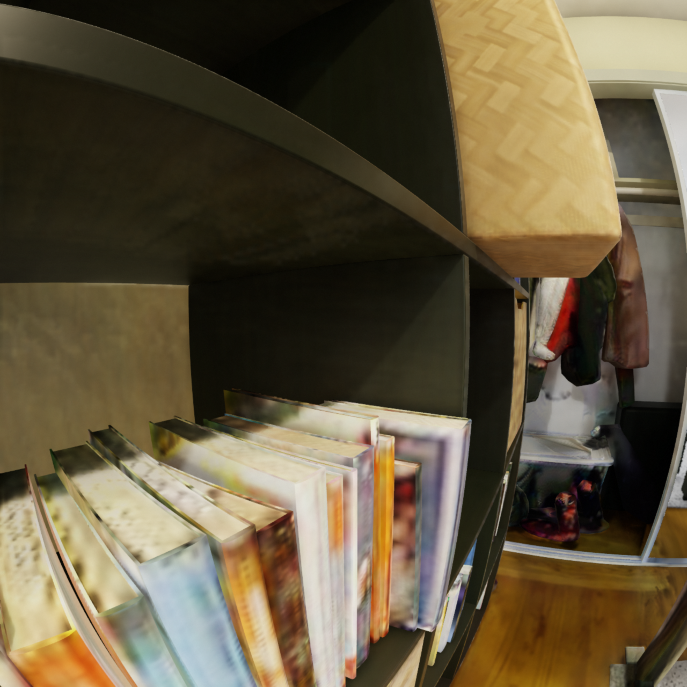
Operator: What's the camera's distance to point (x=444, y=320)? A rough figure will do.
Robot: 27 cm
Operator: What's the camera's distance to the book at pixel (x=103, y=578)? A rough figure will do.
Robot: 8 cm
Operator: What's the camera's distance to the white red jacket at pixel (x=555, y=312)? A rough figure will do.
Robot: 116 cm
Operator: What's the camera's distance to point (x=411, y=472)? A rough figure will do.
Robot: 23 cm
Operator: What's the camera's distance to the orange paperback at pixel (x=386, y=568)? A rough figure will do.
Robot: 23 cm
